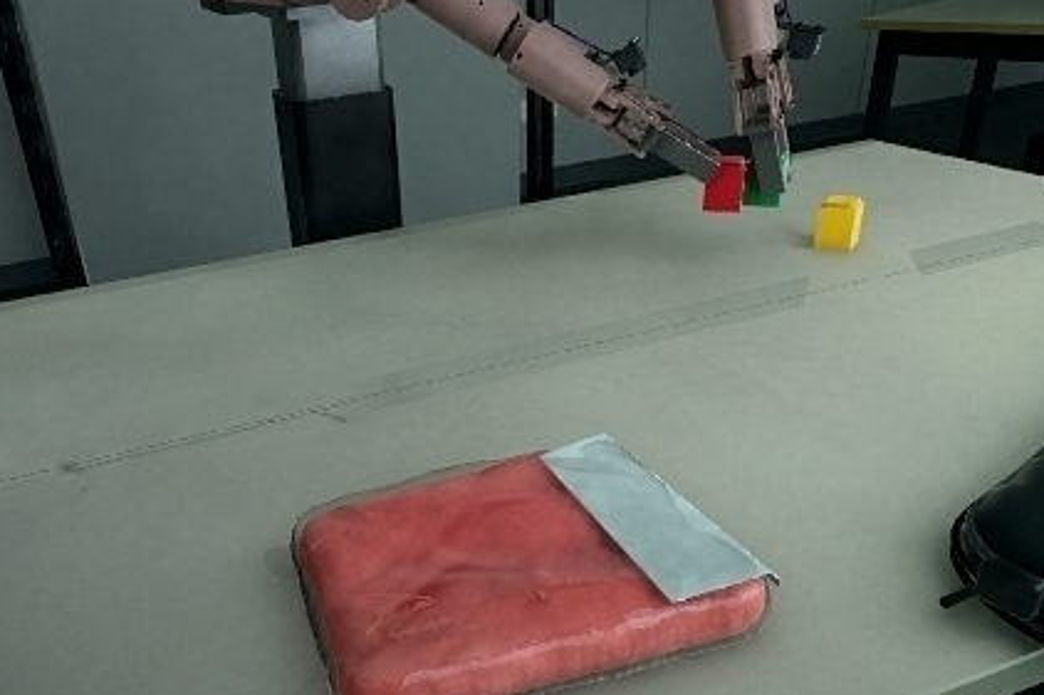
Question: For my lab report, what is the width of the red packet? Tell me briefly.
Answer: The physical width of the red packet comes out to 20.4 centimeters.

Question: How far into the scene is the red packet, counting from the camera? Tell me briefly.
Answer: The red packet lies at roughly 42.9 centimeters from the camera.

